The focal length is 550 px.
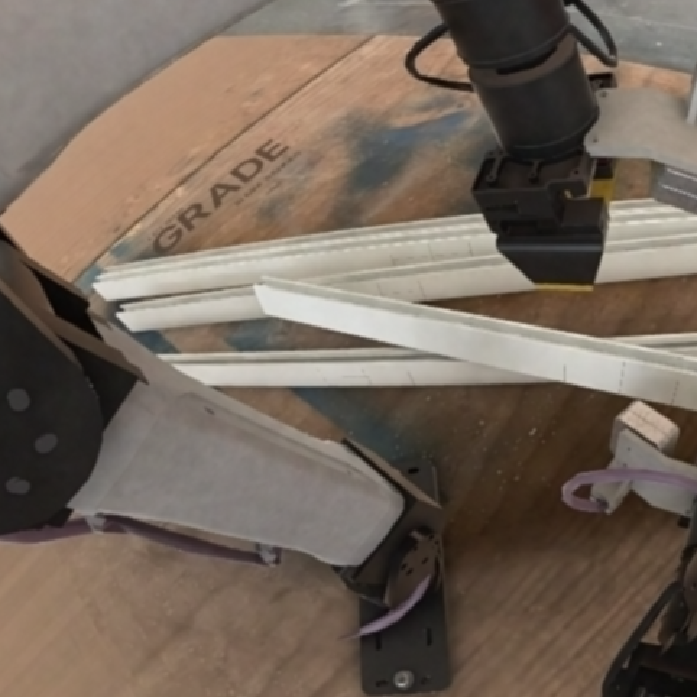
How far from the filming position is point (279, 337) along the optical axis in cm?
64.3

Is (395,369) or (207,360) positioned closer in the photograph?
(395,369)

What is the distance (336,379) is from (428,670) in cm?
29.6

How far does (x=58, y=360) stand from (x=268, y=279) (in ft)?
1.543

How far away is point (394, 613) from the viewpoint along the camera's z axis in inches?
14.88

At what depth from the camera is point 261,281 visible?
0.710 m

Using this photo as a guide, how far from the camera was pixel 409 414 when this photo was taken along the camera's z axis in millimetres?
519

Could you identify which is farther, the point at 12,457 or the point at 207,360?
the point at 207,360

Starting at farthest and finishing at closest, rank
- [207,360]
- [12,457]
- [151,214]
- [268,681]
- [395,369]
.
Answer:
[151,214]
[207,360]
[395,369]
[268,681]
[12,457]

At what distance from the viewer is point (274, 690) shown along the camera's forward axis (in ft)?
1.321

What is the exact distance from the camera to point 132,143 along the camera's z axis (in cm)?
124.0

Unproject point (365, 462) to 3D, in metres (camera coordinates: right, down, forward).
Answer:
(0.010, 0.068, 0.326)

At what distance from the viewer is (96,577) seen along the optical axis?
53.0cm

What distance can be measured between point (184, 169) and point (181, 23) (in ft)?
3.222

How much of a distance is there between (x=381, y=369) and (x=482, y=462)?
0.429 feet

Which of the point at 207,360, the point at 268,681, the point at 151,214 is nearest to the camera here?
the point at 268,681

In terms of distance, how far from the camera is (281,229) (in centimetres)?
77.1

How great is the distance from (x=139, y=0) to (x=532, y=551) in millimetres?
430

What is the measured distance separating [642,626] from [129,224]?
1000 millimetres

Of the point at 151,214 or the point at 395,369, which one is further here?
the point at 151,214

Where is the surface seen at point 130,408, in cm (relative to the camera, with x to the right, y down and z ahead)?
(-6.5, 1.9, 15.7)

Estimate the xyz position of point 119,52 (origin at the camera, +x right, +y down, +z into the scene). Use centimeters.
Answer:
(-5.6, -7.0, 11.1)

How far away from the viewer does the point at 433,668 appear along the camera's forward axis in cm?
36.3
